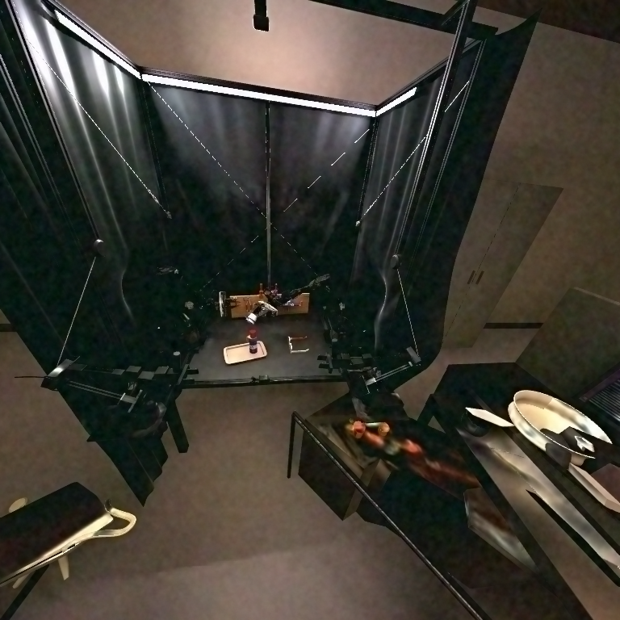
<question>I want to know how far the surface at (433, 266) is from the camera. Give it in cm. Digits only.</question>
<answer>85.3</answer>
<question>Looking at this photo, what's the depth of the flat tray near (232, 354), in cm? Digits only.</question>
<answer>127.8</answer>
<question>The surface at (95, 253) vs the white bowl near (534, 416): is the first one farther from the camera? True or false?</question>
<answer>False</answer>
